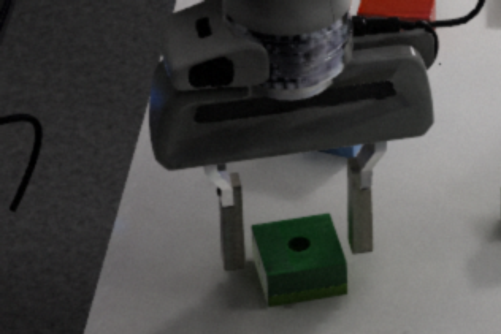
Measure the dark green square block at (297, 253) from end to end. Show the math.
True span ≈ 6.1 cm
Edges: (260, 260), (342, 247)
Span in pixels = √((342 − 260)² + (260 − 247)²) = 83 px
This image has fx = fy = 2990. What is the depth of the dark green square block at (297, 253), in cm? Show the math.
Distance from the camera = focal length × true span ÷ span in pixels = 2990 × 6.1 ÷ 83 = 219.7 cm
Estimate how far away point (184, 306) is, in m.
2.18
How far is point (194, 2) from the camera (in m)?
2.48
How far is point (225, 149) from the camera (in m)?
2.10
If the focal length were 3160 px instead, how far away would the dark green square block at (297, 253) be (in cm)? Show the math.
Distance from the camera = focal length × true span ÷ span in pixels = 3160 × 6.1 ÷ 83 = 232.2 cm
